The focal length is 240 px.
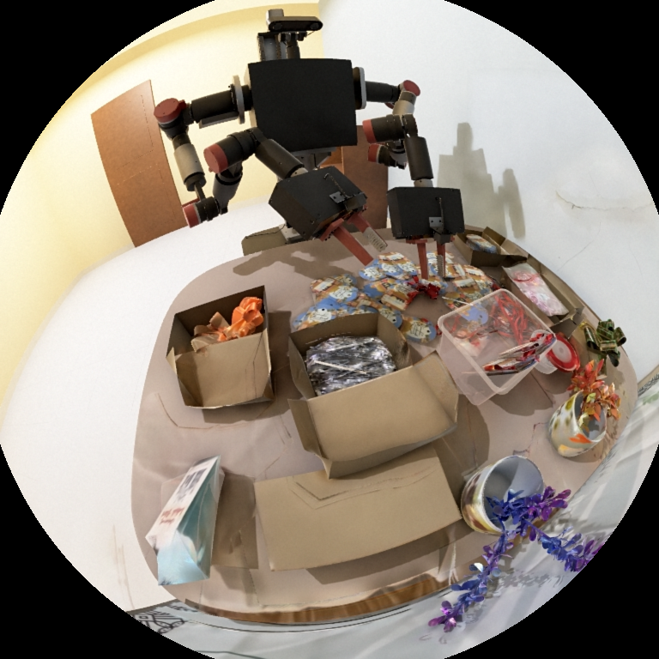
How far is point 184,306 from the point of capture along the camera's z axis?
0.521 m

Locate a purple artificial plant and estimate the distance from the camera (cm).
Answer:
[522, 510], 13.2 cm

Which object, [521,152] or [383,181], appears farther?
[383,181]

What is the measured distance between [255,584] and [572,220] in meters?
1.036

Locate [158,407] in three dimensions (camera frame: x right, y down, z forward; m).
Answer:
(-0.300, 0.136, 0.332)

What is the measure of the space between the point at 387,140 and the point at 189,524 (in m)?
0.635

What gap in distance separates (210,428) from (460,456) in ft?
1.156

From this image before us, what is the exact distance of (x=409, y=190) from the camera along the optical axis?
1.126 ft

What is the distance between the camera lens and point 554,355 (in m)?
0.284

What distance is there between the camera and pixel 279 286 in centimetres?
53.3

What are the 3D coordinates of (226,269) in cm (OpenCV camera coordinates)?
(-29.0, -16.7, 61.8)

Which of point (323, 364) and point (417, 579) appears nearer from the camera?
point (417, 579)

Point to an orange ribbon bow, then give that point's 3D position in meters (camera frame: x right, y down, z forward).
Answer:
(210, 334), at (-0.209, 0.008, 0.387)

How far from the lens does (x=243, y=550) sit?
188 millimetres

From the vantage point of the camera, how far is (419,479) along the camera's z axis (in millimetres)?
197

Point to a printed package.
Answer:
(190, 498)

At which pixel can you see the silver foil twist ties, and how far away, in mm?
(326, 378), 350 mm

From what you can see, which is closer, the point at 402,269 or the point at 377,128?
the point at 377,128

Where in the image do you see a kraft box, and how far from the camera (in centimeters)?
(293,520), 18.0 centimeters

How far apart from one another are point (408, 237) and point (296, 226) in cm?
20.7

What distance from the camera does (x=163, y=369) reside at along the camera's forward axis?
1.277 feet

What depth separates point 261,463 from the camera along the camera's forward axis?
0.889 feet
